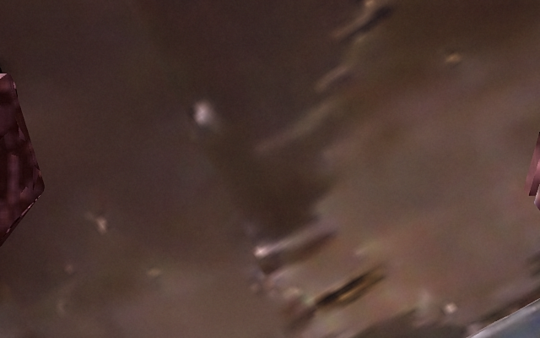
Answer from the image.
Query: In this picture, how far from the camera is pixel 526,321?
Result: 7.2 inches
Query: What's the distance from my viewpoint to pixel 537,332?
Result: 7.2 inches
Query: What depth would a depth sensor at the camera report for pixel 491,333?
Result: 7.3 inches
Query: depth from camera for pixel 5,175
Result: 2.8 inches
